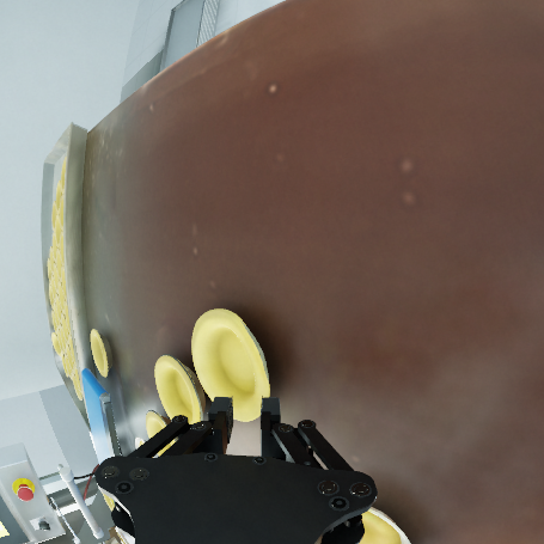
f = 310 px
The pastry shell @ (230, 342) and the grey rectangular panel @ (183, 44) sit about 1923 millimeters from each other.
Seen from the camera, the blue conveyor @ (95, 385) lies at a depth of 394 millimeters.
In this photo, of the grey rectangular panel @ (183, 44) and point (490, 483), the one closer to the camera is point (490, 483).
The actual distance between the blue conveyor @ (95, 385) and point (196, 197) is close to 352 millimeters.
